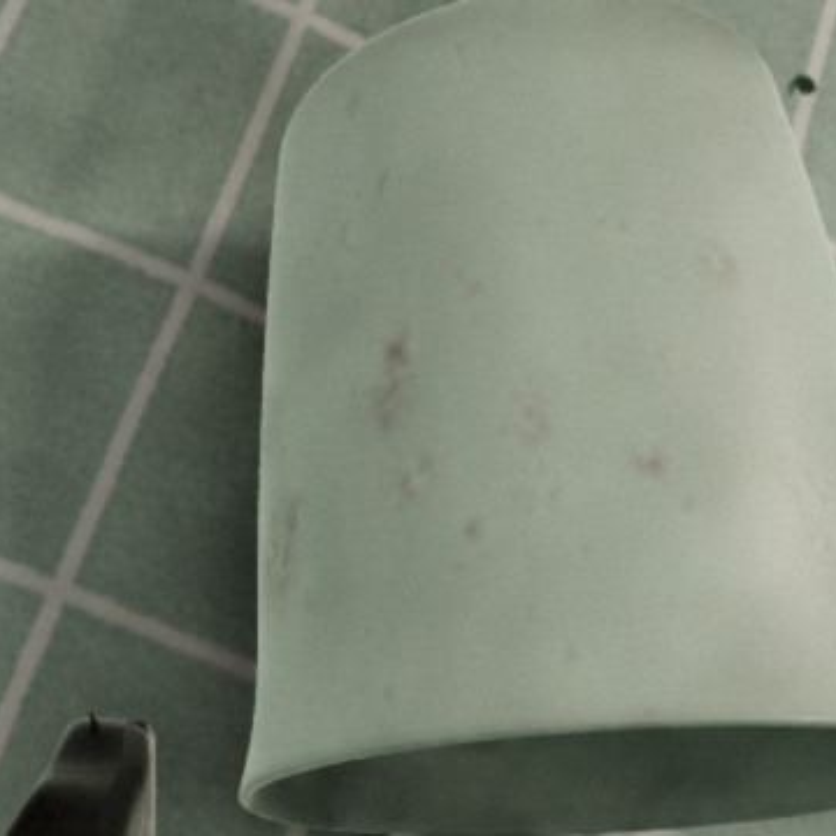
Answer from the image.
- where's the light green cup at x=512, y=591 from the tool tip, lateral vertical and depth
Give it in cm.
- Left: 1.6 centimeters, up: 1.1 centimeters, forward: 1.7 centimeters
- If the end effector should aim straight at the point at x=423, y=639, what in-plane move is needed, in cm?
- Left: 2.3 centimeters, up: 0.6 centimeters
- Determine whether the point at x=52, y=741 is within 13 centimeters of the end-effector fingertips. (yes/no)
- Yes
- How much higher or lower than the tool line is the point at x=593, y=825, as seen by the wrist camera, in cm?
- Down: 4.3 centimeters
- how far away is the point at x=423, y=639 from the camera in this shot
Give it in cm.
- 13.4 centimeters
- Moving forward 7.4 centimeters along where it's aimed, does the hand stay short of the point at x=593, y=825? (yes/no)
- No
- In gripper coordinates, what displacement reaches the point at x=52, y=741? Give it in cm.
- Left: 6.1 centimeters, down: 3.0 centimeters, forward: 5.7 centimeters
